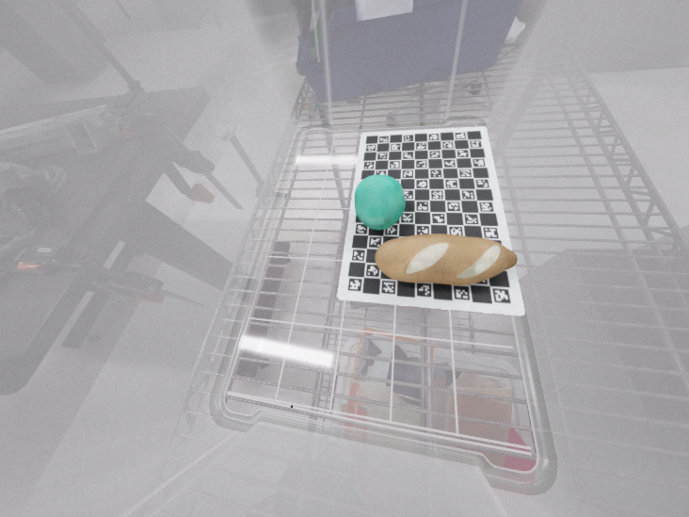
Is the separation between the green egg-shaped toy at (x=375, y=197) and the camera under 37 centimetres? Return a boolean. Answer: True
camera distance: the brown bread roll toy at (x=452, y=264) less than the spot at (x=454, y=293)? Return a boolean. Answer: True
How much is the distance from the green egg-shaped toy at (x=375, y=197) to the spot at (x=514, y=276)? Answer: ~18 centimetres.
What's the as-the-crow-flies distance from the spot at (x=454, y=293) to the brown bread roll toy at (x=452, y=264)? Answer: ~6 centimetres.
